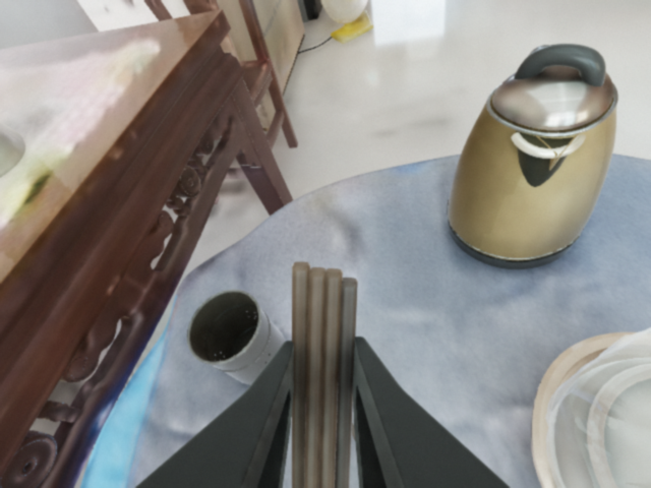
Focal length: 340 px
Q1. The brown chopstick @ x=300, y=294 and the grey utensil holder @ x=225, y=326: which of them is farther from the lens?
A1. the grey utensil holder

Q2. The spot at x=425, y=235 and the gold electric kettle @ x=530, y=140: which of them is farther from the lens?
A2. the spot at x=425, y=235

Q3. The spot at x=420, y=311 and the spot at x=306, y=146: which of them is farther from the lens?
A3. the spot at x=306, y=146

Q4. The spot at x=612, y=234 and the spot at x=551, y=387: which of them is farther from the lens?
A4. the spot at x=612, y=234

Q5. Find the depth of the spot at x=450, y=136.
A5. 1447 mm

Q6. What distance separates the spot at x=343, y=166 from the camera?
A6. 1489 mm

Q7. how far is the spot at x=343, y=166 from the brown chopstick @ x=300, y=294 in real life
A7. 1431 mm

